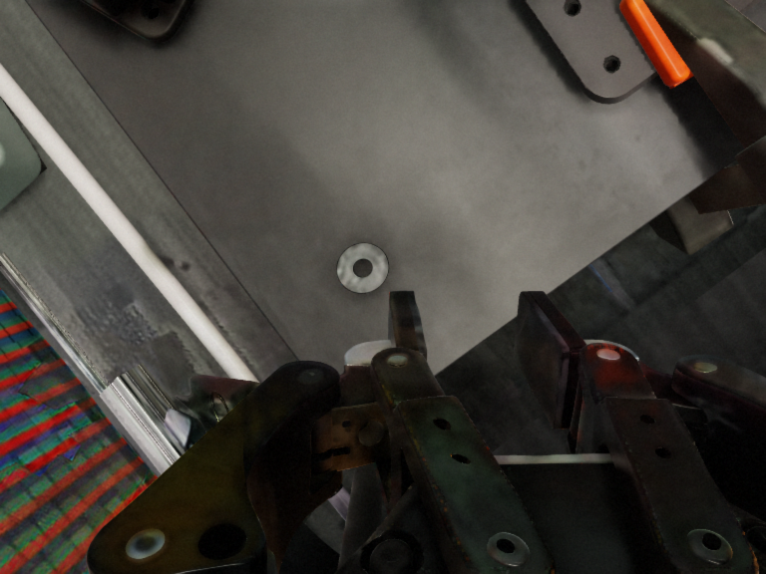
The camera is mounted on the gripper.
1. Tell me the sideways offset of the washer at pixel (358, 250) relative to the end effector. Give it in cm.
3.0 centimetres to the left
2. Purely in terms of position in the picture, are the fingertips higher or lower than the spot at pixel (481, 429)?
Higher
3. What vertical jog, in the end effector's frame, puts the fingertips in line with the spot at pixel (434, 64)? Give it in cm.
6.9 centimetres up
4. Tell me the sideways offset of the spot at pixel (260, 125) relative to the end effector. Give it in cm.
6.8 centimetres to the left
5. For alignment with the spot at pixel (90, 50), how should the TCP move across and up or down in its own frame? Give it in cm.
13.3 centimetres to the left and 7.4 centimetres up
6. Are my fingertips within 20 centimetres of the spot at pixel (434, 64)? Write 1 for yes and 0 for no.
1
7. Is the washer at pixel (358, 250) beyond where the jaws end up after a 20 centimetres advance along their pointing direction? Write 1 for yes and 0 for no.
0
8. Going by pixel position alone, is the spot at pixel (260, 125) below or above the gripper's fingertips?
Above
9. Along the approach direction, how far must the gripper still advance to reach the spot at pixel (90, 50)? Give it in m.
About 0.097 metres
